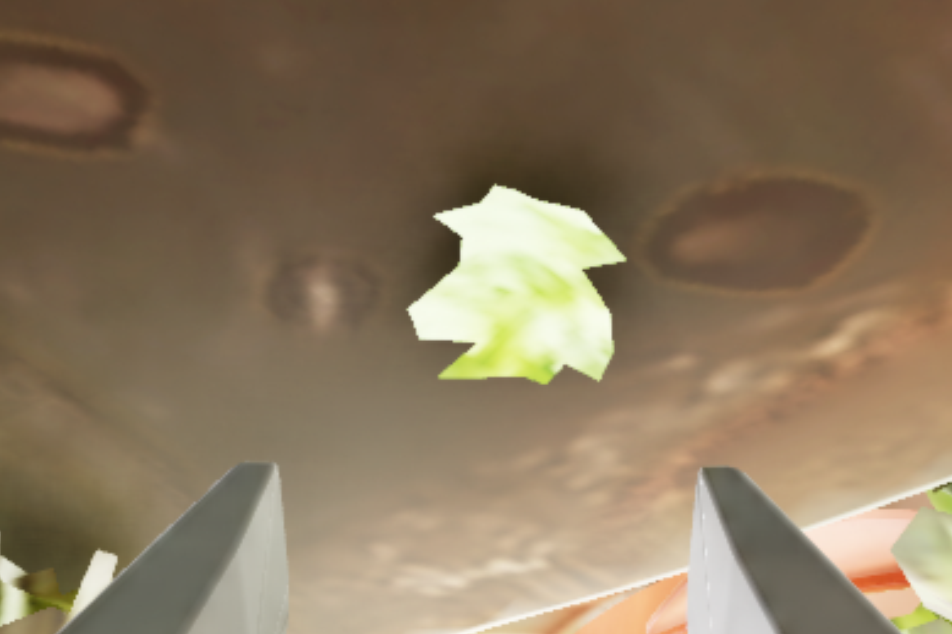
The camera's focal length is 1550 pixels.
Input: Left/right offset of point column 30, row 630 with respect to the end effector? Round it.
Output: 4 cm left
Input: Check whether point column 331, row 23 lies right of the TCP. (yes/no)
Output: No
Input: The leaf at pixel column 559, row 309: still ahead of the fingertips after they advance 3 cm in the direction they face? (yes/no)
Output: No
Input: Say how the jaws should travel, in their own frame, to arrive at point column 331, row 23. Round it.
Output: 1 cm left / 4 cm up / 1 cm forward
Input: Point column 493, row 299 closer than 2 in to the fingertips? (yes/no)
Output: Yes
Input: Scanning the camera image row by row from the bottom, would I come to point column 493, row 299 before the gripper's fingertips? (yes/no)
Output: No
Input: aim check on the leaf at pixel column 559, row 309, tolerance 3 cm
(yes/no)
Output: Yes
